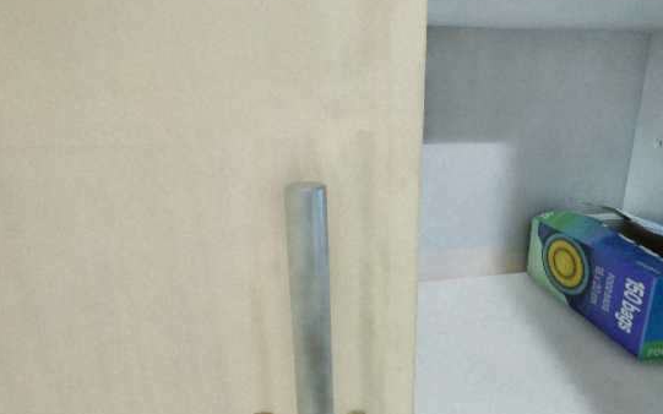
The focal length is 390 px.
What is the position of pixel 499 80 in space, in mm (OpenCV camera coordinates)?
(192, -143, 433)

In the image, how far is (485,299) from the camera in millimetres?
430

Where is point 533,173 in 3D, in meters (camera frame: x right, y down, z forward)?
(0.251, -0.041, 0.465)

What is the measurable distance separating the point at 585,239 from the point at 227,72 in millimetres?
394

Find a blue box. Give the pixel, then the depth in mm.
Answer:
(653, 290), 295 mm

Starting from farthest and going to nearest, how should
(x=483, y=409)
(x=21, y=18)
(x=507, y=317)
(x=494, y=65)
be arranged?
(x=494, y=65), (x=507, y=317), (x=483, y=409), (x=21, y=18)

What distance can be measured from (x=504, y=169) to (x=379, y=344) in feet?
1.216

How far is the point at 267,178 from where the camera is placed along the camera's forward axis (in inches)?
5.40

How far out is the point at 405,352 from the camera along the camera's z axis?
6.31 inches

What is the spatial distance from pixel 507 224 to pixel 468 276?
82mm

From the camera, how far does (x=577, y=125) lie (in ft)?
1.499

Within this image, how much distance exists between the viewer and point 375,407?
16.5 centimetres

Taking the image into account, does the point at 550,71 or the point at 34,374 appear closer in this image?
the point at 34,374

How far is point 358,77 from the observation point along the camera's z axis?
133mm

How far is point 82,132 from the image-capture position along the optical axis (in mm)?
128

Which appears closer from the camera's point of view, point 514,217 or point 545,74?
point 545,74

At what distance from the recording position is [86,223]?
5.29 inches

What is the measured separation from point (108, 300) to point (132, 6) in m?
0.093
